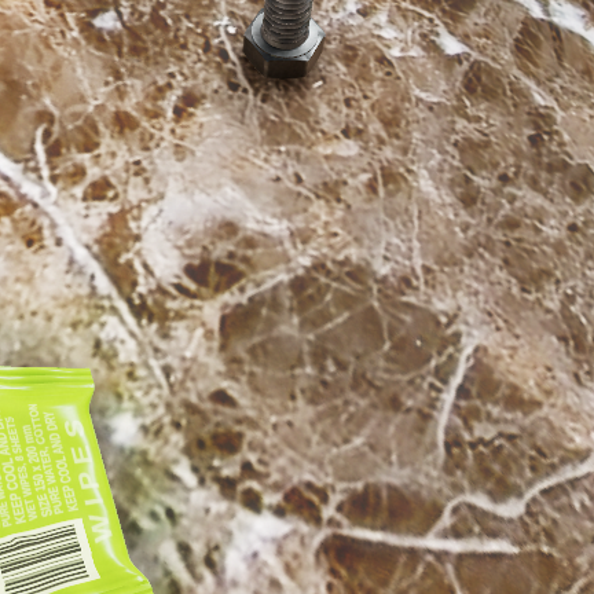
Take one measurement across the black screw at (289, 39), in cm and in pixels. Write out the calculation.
Real span ≈ 2.4 cm
Edge pixels: (243, 39), (324, 39)
Apparent span = 324 - 243 = 81 px
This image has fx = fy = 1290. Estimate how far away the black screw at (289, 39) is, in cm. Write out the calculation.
Depth = focal length · real span / apparent span = 1290 · 2.4 / 81 = 38.2 cm
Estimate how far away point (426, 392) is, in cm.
33.3
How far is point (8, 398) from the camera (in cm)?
31.7
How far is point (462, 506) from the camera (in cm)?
31.7
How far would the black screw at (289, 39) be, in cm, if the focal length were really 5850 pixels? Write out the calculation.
Depth = focal length · real span / apparent span = 5850 · 2.4 / 81 = 173.3 cm
